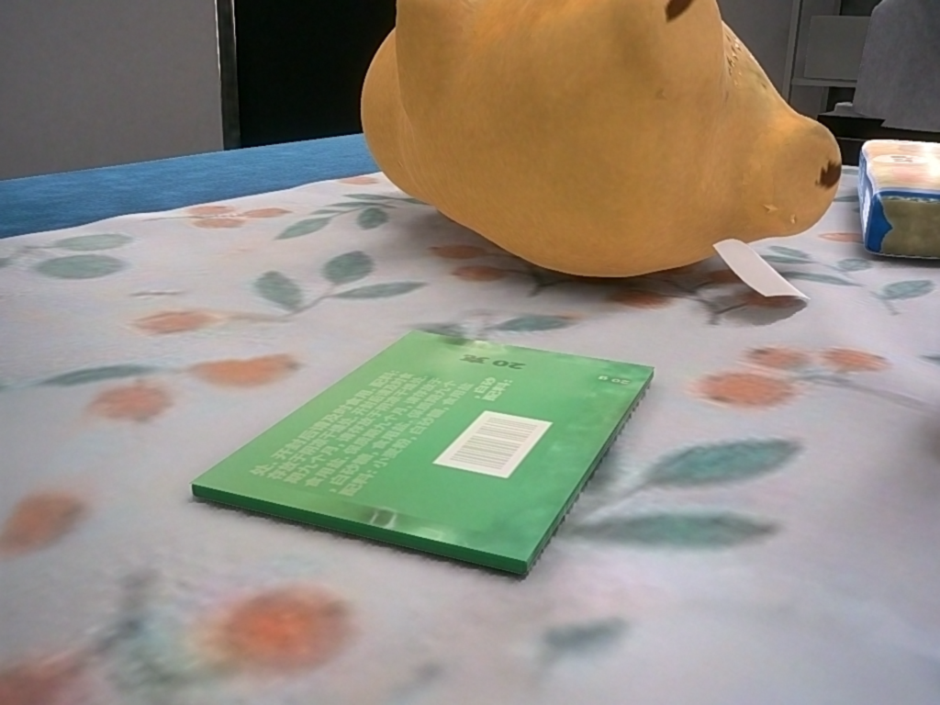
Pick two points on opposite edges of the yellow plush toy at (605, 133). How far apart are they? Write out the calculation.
Real span ≈ 18.7 cm
Edge pixels: (360, 106), (841, 159)
Span in pixels = √((841 - 360)² + (159 - 106)²) = 484 px
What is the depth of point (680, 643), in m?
0.135
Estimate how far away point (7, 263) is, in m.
0.330
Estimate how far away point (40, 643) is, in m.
0.134
